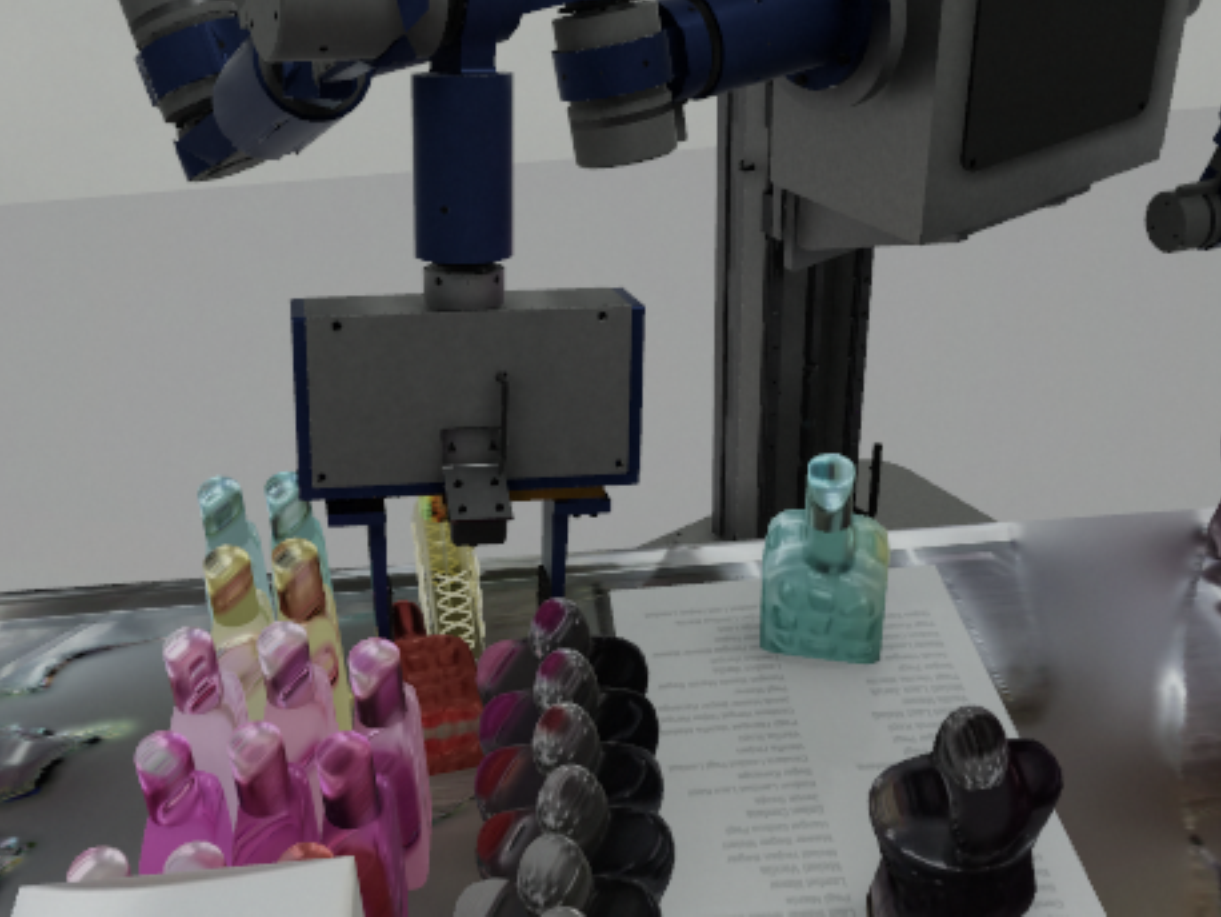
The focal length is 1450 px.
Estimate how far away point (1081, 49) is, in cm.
113.3
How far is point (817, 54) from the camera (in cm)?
107.4
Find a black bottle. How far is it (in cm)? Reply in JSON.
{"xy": [961, 803], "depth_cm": 54.6}
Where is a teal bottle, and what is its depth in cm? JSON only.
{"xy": [809, 579], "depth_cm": 71.1}
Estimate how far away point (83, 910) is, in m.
0.453
